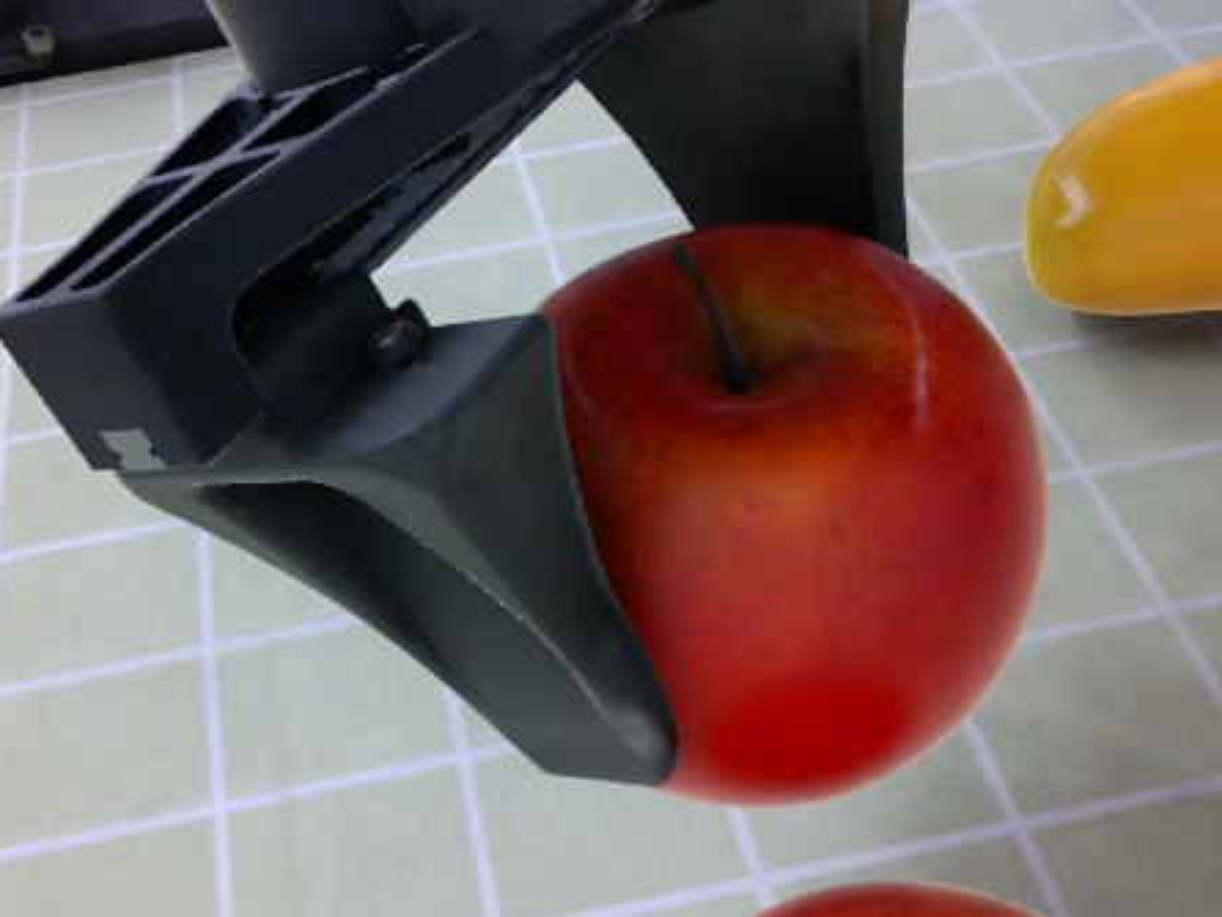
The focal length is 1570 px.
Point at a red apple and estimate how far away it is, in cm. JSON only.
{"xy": [704, 410], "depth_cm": 18.5}
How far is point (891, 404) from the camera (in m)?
0.184
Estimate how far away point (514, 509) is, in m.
0.160
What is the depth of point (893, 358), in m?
0.189
